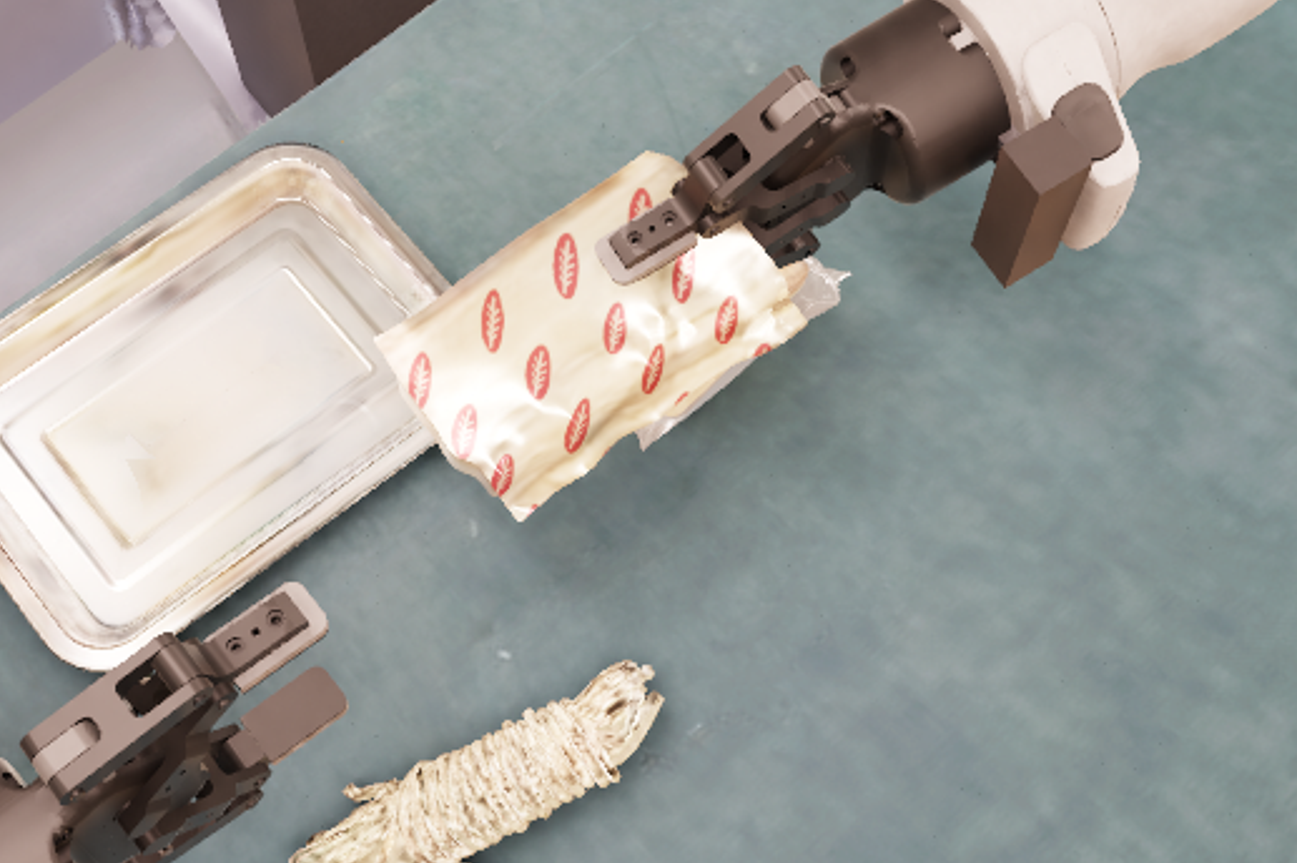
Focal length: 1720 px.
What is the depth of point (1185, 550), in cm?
82.9
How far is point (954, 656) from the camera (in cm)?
80.8
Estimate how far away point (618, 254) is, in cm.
68.7
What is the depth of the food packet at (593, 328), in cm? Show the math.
Actual span: about 15.1 cm
Edge pixels: (434, 437), (744, 226)
Apparent span = sqrt((744 - 434)^2 + (437 - 226)^2) = 375 px
Depth = focal length * actual span / apparent span = 1720 * 15.1 / 375 = 69.3 cm
